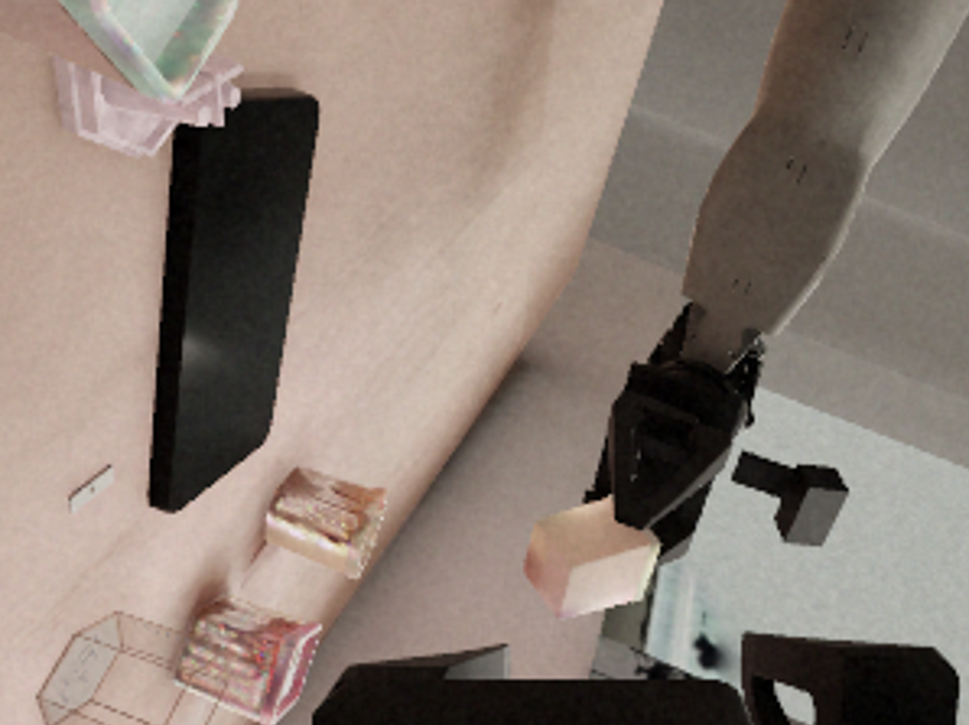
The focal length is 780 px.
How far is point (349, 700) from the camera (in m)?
0.13
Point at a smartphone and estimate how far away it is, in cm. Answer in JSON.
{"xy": [268, 144], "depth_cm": 25.5}
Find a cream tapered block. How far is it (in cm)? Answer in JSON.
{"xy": [596, 551], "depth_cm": 36.1}
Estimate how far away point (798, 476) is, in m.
0.44
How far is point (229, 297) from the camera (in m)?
0.27
